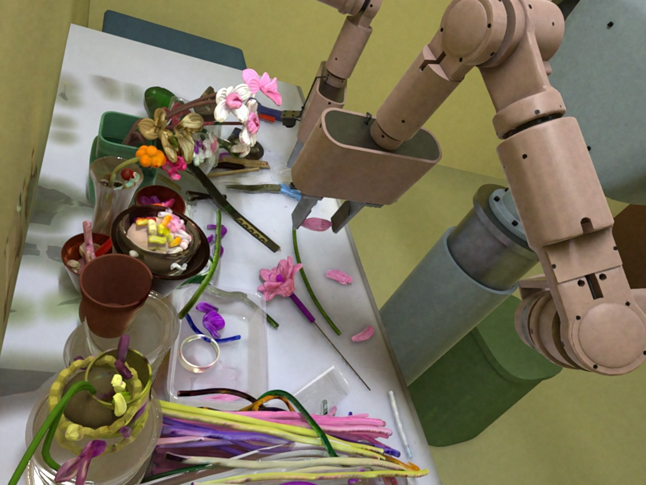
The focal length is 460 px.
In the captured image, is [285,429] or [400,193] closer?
[285,429]

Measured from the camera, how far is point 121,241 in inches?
19.24

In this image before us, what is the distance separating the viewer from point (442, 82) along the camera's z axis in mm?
410

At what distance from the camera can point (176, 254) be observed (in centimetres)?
49.0

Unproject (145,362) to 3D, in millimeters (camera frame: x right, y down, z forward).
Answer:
(-137, 93, 356)

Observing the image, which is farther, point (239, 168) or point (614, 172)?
point (239, 168)

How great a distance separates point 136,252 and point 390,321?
0.666m

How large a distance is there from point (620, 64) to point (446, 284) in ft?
1.471

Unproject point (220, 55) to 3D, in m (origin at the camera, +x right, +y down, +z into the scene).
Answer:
(-0.418, -0.761, 1.877)

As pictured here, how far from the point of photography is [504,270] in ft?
2.734

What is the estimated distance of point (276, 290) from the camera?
28.33 inches

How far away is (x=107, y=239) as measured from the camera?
0.623 meters

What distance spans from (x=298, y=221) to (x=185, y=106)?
0.852 ft

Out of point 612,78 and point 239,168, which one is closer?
point 612,78

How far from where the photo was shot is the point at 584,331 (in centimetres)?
37.0

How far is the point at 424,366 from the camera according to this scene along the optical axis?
1051 mm

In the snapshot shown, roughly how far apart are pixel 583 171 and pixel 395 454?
40.5cm
